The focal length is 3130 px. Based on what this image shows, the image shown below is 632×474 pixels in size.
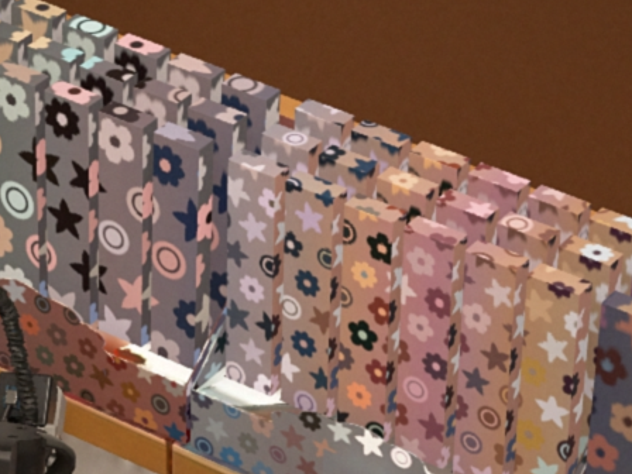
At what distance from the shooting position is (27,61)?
168.2cm

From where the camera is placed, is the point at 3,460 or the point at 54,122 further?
the point at 54,122

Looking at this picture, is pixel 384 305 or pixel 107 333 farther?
pixel 107 333

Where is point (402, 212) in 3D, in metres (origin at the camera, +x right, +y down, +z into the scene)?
(0.043, -0.012, 1.541)

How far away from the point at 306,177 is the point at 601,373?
7.20 inches

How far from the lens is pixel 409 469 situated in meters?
1.571

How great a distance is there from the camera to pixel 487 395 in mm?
1551

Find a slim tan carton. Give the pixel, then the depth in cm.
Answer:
(564, 351), 150.8 cm

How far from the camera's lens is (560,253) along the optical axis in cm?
152.2

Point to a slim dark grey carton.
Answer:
(181,313)

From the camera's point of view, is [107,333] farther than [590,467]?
Yes

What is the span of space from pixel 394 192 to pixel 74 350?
21.9 cm

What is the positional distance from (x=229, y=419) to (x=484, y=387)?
155 mm

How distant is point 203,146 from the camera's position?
1.586 m

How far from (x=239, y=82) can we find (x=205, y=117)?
3.6 centimetres

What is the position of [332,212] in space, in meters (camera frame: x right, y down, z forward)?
(0.008, -0.012, 1.553)

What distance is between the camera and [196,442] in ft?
5.431

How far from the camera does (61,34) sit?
5.582 ft

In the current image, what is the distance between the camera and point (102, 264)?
5.451 ft
